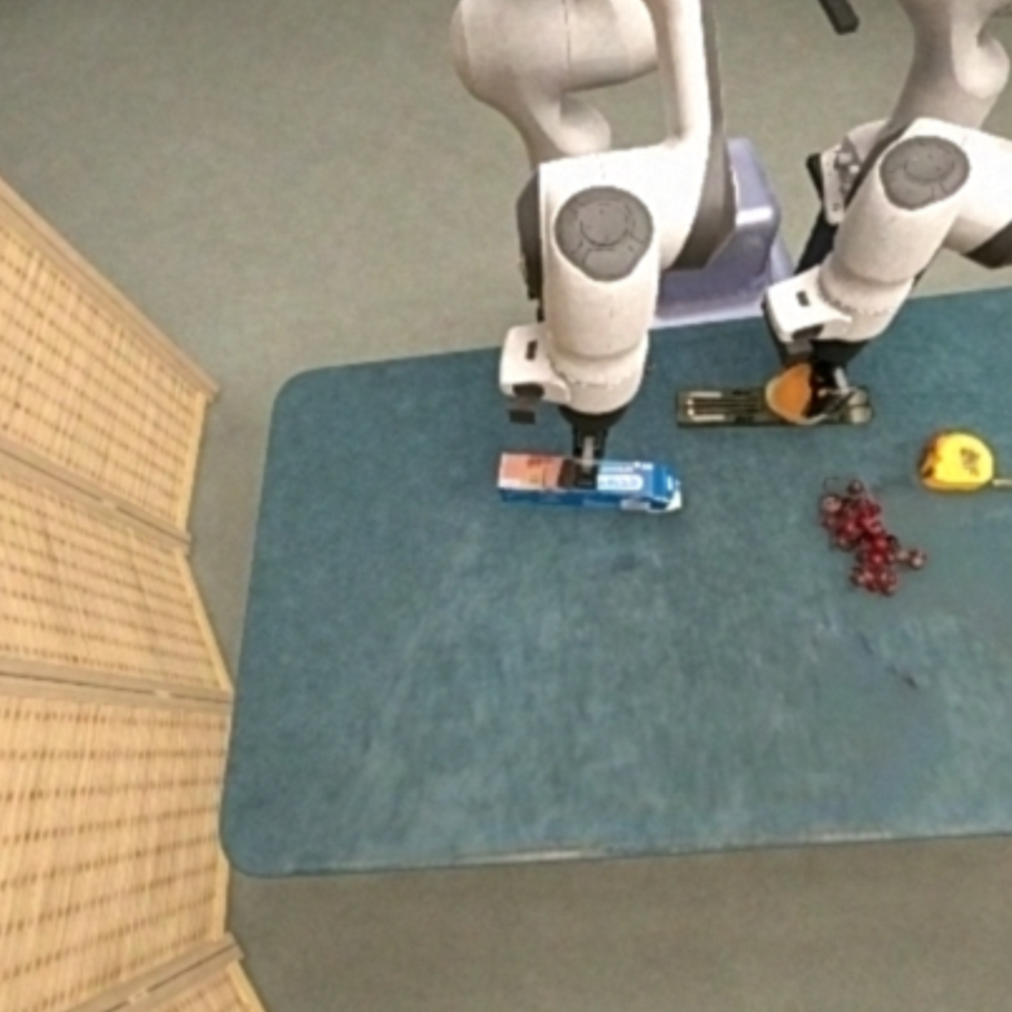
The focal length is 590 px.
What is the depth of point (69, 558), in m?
1.189
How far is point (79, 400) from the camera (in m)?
1.364
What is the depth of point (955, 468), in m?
0.754
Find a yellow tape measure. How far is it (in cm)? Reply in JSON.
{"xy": [955, 455], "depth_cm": 76.1}
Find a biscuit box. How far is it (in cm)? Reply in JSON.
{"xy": [644, 478], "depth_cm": 76.8}
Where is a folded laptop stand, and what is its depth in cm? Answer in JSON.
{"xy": [716, 413], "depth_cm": 83.0}
